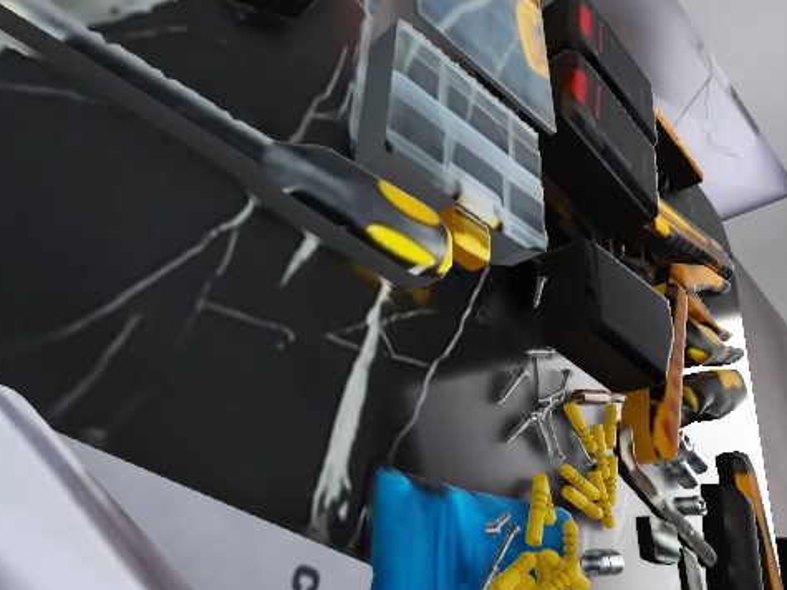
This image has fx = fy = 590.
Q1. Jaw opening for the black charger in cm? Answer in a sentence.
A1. The physical width of the black charger comes out to 7.4 centimetres.

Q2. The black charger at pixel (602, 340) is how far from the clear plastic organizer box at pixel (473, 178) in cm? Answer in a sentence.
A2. The Euclidean distance from the clear plastic organizer box at pixel (473, 178) to the black charger at pixel (602, 340) measures 9.1 centimetres.

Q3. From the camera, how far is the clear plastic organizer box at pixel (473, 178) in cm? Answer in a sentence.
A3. Seen from the camera, the clear plastic organizer box at pixel (473, 178) lies at a depth of 22.7 centimetres.

